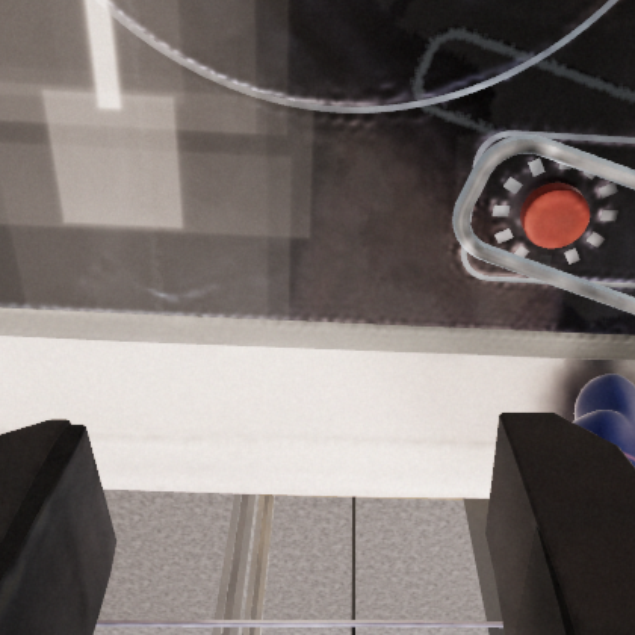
How far are the fingers' ends from pixel 588,105 (mm)?
Answer:
76 mm
pointing line of jaws within 28 mm of pixel 401,490
(Y/N)
Answer:
N
Pixel 401,490: still ahead of the fingertips after they advance 30 mm in the direction they face? (Y/N)
Answer:
Y
